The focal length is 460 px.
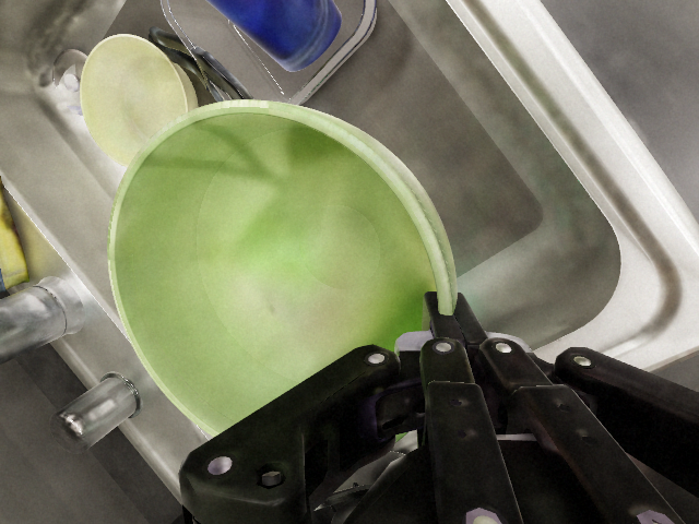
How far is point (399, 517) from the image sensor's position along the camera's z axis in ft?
0.248

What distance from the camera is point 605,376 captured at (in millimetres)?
110

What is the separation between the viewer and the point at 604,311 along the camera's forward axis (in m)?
0.257

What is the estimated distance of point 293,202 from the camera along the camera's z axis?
0.238 metres

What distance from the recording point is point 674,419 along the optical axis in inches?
3.87

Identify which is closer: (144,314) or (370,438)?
(370,438)

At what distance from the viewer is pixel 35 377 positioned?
1.579 ft

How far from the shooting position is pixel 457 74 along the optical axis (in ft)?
1.182

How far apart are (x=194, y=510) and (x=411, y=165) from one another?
352 mm

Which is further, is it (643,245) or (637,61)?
(643,245)

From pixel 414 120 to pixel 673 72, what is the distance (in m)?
0.199

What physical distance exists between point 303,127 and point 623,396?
147 millimetres

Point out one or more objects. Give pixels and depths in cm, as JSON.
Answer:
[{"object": "black utensil", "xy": [216, 71], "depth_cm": 35.1}]

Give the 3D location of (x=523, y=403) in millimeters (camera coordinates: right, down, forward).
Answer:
(37, 30, 97)

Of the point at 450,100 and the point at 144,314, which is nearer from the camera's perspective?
the point at 144,314

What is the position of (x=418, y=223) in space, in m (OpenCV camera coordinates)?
(0.021, -0.012, 0.139)

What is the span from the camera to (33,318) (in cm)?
37.9
